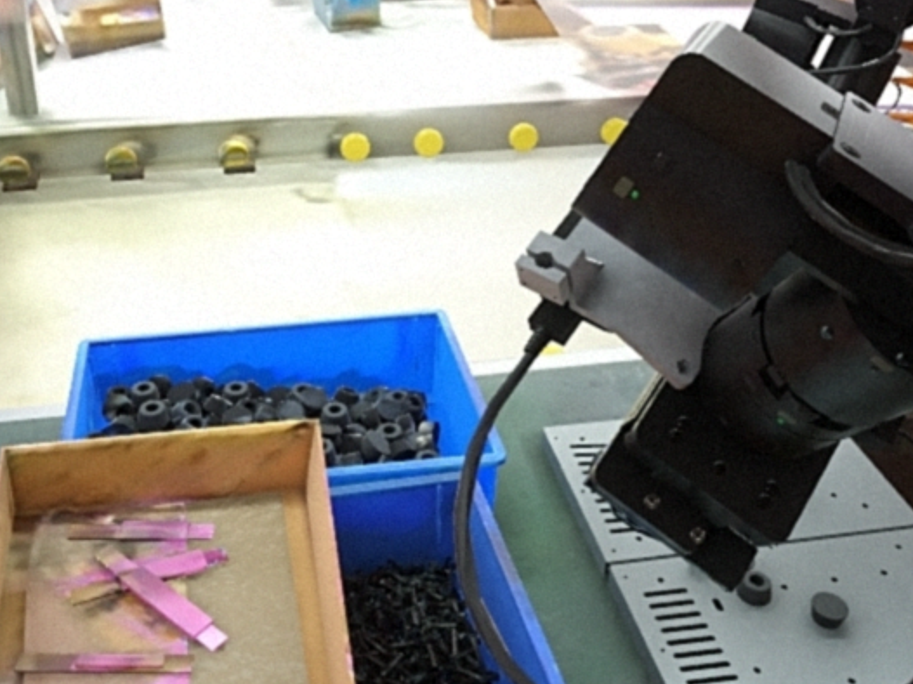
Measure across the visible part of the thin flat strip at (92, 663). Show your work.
Actual size ≈ 9.0 cm
Opposite edges: (17, 663), (192, 663)
Apparent size = 192 − 17 = 175 px
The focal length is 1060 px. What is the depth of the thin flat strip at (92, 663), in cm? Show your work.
Distance = focal length × actual size ÷ apparent size = 1060 × 9.0 ÷ 175 = 54.5 cm
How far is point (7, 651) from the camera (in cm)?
55.8
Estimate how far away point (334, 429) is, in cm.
77.4
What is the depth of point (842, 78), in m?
0.877
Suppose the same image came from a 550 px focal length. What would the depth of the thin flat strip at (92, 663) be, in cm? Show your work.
Distance = focal length × actual size ÷ apparent size = 550 × 9.0 ÷ 175 = 28.3 cm
